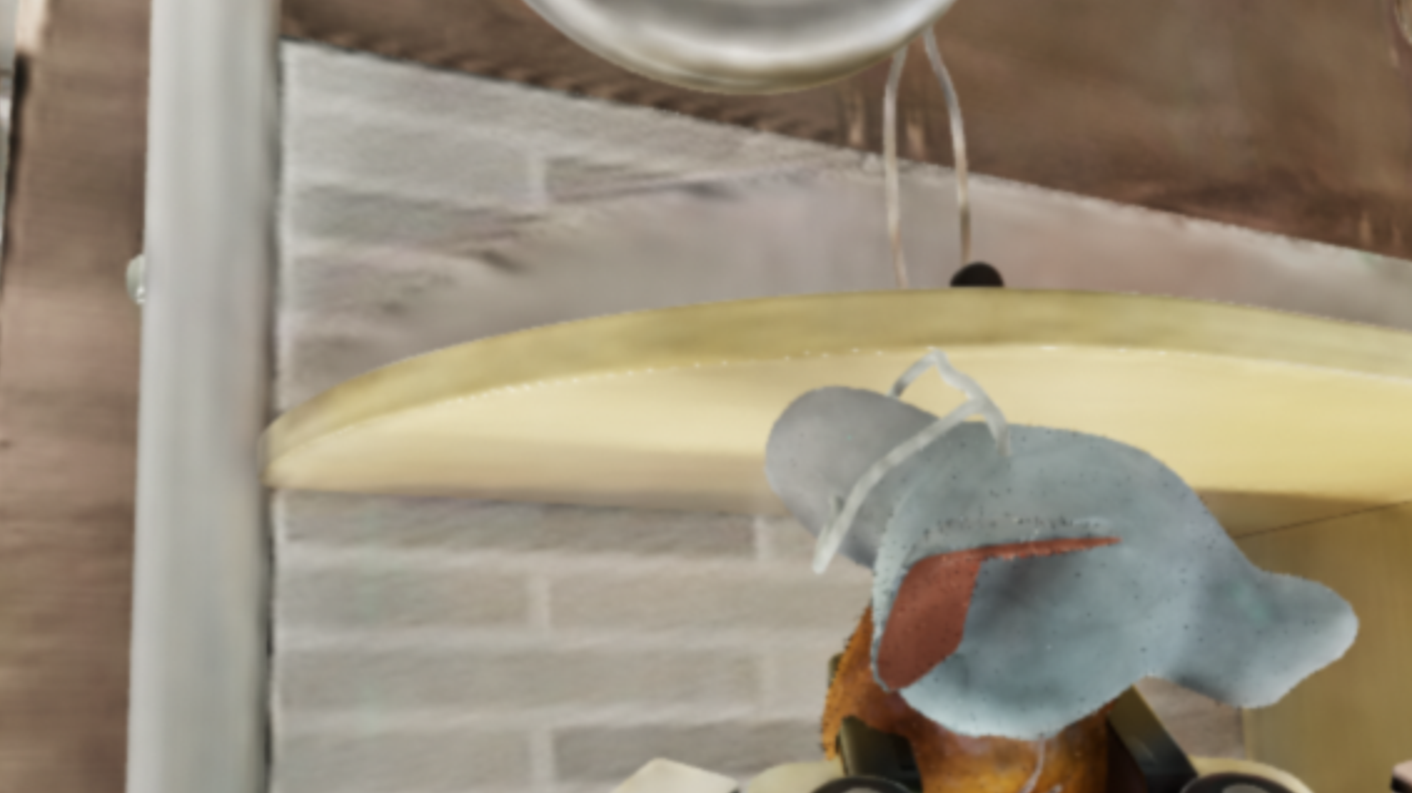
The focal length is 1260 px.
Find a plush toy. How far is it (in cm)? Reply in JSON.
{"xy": [1081, 544], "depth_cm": 10.3}
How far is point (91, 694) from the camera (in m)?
0.257
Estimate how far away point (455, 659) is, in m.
0.266
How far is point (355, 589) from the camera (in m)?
0.259
